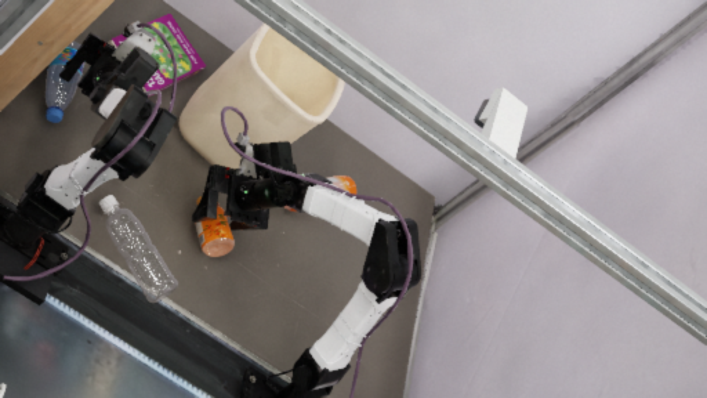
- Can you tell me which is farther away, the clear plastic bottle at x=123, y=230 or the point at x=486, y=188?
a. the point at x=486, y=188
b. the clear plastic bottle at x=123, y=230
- a
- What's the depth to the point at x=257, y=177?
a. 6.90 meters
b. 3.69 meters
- b
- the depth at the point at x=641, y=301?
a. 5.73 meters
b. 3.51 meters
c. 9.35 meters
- b
